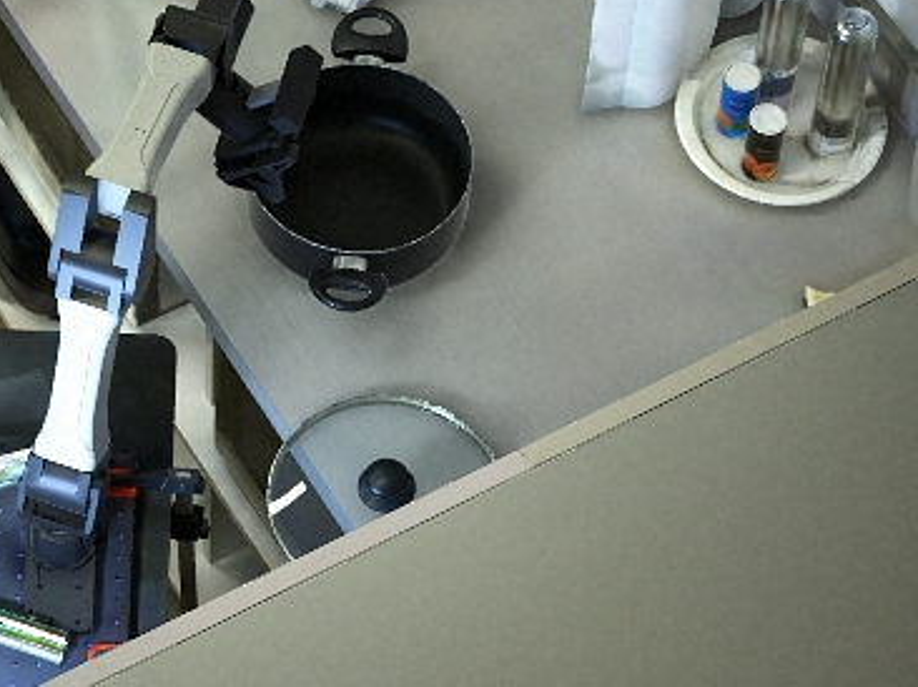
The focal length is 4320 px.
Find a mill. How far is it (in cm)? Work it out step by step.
Location: (783, 56)
Opposite edges: (757, 31), (804, 40)
Size in pixels = sqrt((804 - 757)**2 + (40 - 31)**2) = 48 px
True size ~ 5.2 cm
Distance = focal length * true size / size in pixels = 4320 * 5.2 / 48 = 468.0 cm
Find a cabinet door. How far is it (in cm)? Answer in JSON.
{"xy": [650, 402], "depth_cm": 306.0}
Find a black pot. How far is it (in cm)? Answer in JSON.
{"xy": [392, 164], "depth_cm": 470.9}
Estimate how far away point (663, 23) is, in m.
4.637
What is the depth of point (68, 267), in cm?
419.8
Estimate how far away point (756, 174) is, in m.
4.697
